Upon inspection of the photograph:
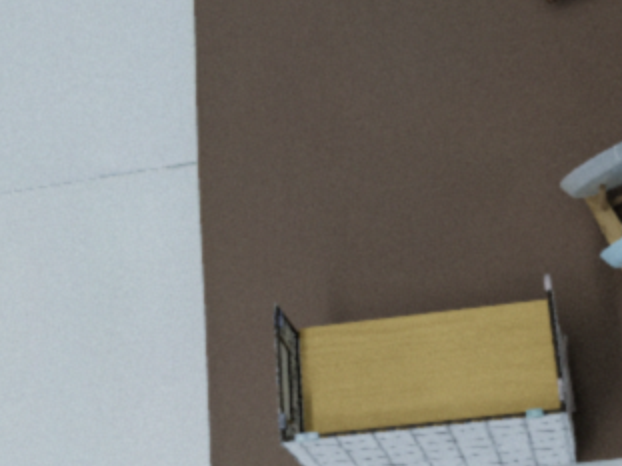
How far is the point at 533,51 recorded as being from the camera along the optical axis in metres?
2.031

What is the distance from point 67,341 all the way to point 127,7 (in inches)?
19.94

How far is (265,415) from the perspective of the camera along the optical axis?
6.297 ft

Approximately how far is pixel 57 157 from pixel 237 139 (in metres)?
0.261

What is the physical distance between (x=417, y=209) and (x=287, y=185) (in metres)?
0.181

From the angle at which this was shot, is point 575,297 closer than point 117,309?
Yes

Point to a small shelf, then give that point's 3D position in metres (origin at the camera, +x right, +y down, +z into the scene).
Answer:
(451, 413), at (0.158, 0.204, 1.713)

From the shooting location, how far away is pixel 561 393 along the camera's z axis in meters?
1.602

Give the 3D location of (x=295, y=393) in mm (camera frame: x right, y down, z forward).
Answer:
(-19, 186, 1756)

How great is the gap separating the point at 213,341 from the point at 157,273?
0.424ft

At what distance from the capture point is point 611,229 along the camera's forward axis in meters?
1.872

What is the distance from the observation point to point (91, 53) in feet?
7.126

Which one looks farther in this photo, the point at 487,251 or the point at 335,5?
the point at 335,5

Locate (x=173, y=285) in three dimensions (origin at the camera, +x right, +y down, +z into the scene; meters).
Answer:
(-0.184, 0.069, 2.013)

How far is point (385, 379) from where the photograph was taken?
1743 millimetres

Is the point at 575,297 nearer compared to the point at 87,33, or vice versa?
the point at 575,297

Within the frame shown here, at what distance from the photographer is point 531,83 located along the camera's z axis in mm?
2014

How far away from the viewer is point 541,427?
164.1 cm
